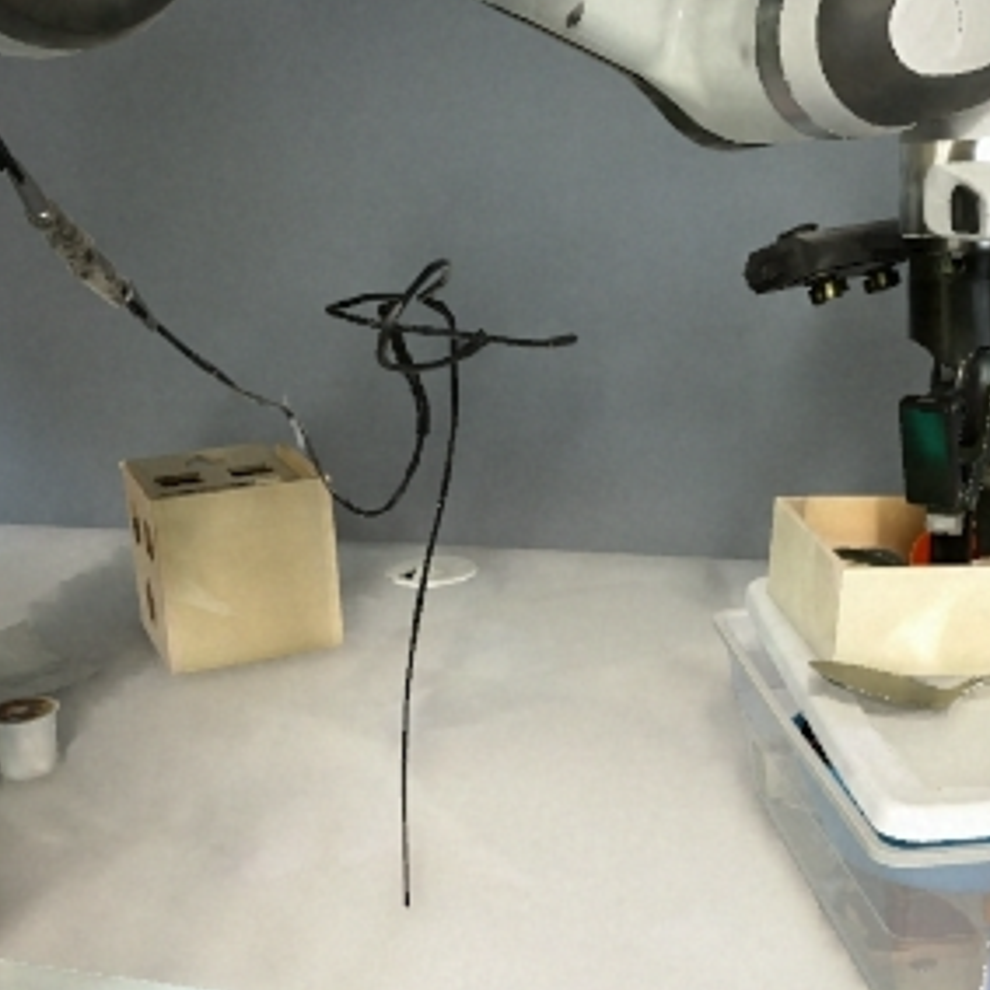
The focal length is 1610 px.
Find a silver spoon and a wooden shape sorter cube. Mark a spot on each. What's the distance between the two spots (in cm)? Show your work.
Silver spoon: at (883, 687), depth ≈ 84.0 cm
Wooden shape sorter cube: at (218, 578), depth ≈ 125.1 cm
Offset in the image plane ≈ 42.0 cm
Depth offset = 125.1 − 84.0 = 41.1 cm
Total distance = √(offset in the image plane² + depth offset²) = √(42.0² + 41.1²) = 58.8 cm
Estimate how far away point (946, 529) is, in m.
0.850
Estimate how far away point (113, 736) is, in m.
1.155
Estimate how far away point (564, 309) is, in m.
1.438
